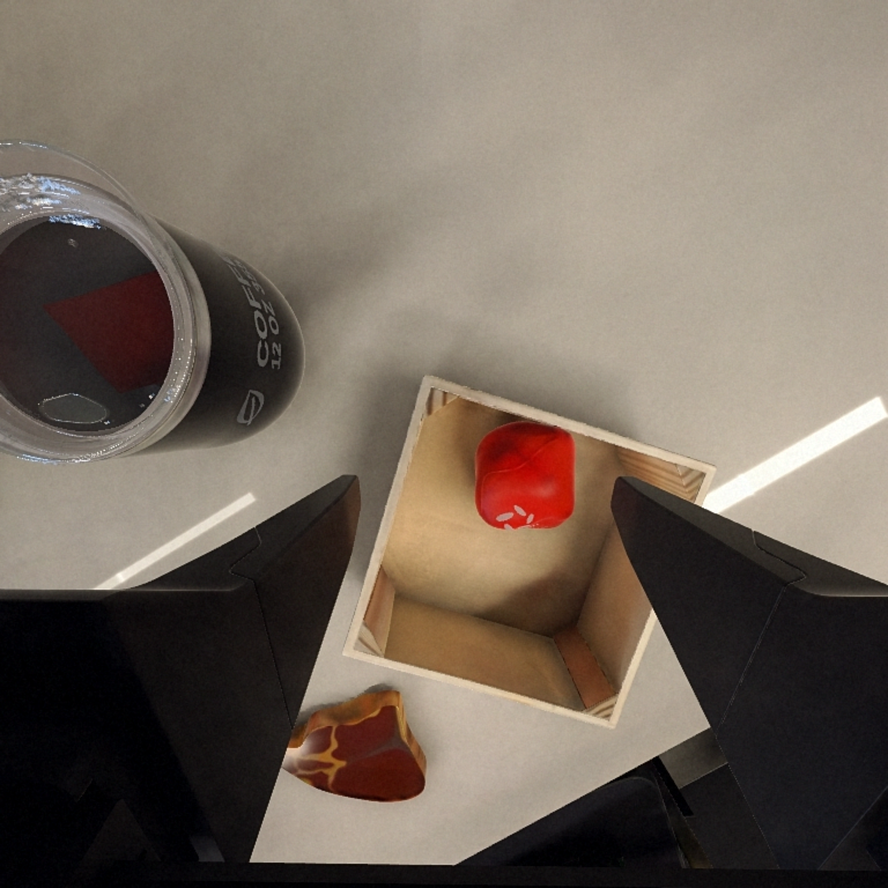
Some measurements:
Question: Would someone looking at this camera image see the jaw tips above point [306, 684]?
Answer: Yes.

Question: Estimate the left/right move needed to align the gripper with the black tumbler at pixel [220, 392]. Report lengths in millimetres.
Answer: Left by 86 mm.

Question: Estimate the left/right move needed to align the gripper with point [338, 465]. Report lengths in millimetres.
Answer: Left by 75 mm.

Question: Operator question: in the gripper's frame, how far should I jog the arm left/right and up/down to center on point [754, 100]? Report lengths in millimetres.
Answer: Right by 152 mm / up by 135 mm.

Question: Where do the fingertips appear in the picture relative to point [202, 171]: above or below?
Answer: Below.

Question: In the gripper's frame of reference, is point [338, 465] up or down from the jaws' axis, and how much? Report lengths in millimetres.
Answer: Down by 51 mm.

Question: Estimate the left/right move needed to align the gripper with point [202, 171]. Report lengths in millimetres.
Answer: Left by 141 mm.

